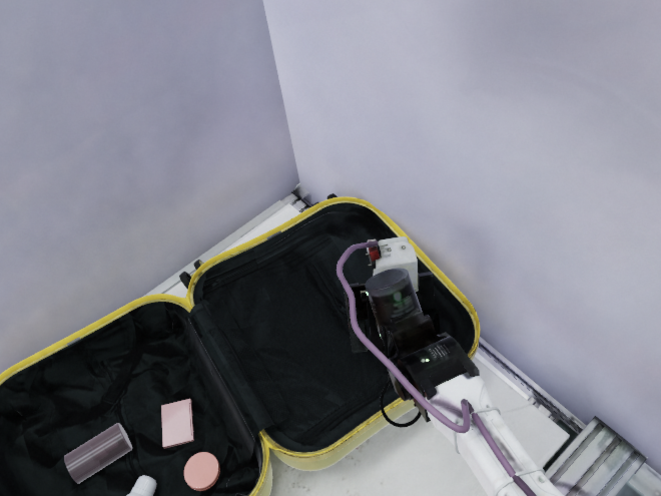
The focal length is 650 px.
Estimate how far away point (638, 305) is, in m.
0.819
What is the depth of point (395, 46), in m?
0.906
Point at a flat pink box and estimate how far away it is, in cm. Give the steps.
Pixel: (174, 424)
Edges: (175, 401), (178, 444)
Span in the image = √((178 - 175)² + (444 - 401)²) = 43 px
Real span ≈ 7.3 cm
Depth = focal length × real span / span in the image = 650 × 7.3 / 43 = 110.3 cm
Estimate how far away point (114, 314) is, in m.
1.148
